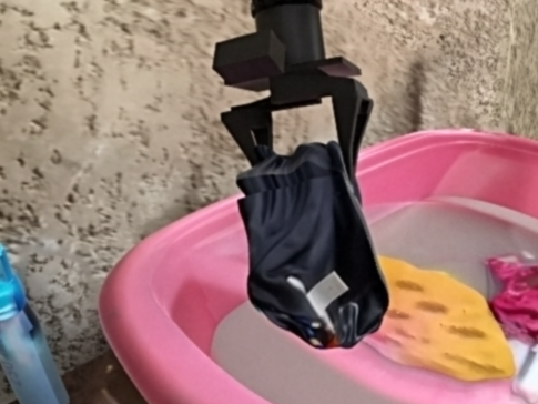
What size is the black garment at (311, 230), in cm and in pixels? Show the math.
Actual size ≈ 15.7 cm
Opposite edges: (302, 144), (324, 349)
Size in pixels = √((324 − 302)² + (349 − 144)²) = 206 px
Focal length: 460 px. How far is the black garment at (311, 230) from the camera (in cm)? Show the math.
Distance = focal length × actual size ÷ size in pixels = 460 × 15.7 ÷ 206 = 35.1 cm
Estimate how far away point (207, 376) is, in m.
0.274
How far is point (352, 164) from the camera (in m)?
0.372
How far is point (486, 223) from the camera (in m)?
0.738
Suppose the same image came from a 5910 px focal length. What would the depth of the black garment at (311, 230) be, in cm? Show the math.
Distance = focal length × actual size ÷ size in pixels = 5910 × 15.7 ÷ 206 = 450.4 cm
